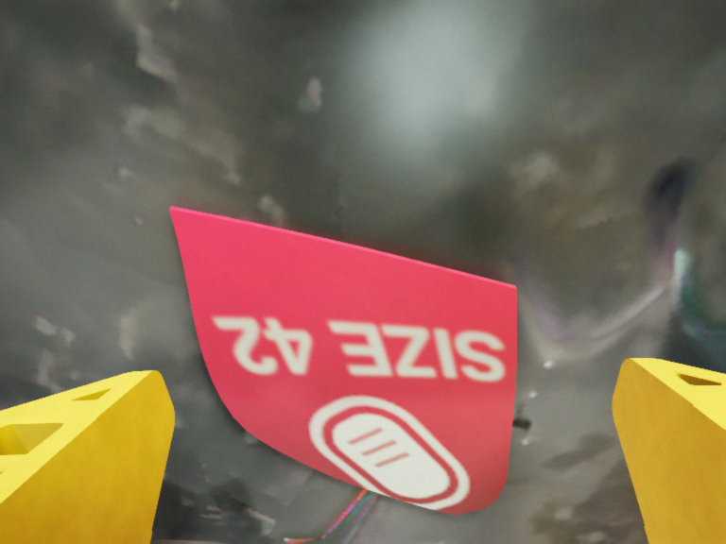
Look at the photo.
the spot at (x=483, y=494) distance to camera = 5 inches.
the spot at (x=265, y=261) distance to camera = 4 inches.
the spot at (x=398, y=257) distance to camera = 4 inches.
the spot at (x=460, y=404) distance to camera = 5 inches.
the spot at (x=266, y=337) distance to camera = 4 inches.
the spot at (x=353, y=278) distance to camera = 4 inches.
